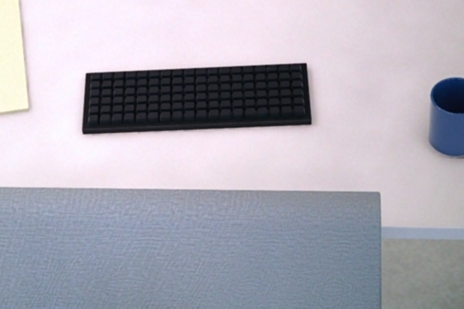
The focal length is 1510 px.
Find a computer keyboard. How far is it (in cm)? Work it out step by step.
Position in the image: (123, 99)
Opposite edges: (83, 103), (309, 93)
Size in pixels = sqrt((309 - 83)^2 + (103 - 93)^2) = 226 px
True size: about 35.8 cm
Distance from the camera = focal length * true size / size in pixels = 1510 * 35.8 / 226 = 239.2 cm
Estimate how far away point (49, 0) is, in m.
2.627
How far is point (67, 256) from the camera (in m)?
2.091
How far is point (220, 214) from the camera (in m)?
2.069
